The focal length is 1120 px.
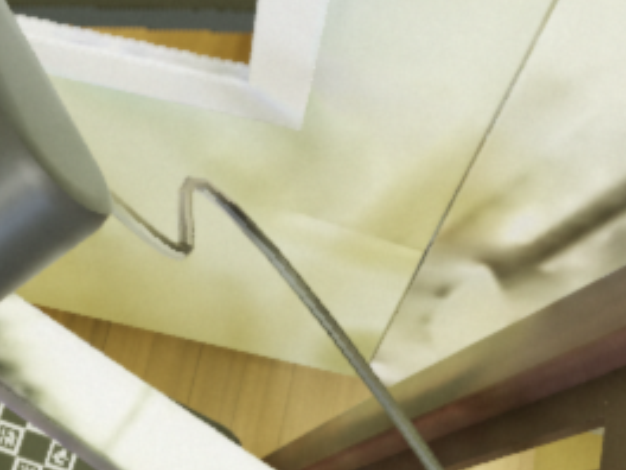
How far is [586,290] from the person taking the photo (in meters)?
0.433

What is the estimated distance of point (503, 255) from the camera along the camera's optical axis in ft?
3.245

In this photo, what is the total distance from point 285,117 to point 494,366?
0.369 metres

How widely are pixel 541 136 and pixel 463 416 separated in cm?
35.9

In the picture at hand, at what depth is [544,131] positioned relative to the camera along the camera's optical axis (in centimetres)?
81.3

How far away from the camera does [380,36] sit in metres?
0.751

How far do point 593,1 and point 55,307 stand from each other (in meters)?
0.823

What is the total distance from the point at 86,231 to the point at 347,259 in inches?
34.90

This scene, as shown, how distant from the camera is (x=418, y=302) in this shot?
111.0 cm

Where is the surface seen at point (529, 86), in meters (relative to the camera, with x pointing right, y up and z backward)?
(0.146, 0.099, -0.769)

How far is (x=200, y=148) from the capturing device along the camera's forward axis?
924 mm

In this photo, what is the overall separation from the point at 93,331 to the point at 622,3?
0.822m

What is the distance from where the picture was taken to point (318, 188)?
946mm

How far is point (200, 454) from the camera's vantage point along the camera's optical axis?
25.2 cm

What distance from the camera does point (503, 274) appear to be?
1.021 metres

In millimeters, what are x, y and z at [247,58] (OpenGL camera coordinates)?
(-45, 120, -768)

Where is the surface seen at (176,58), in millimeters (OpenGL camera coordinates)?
(-95, 123, -784)
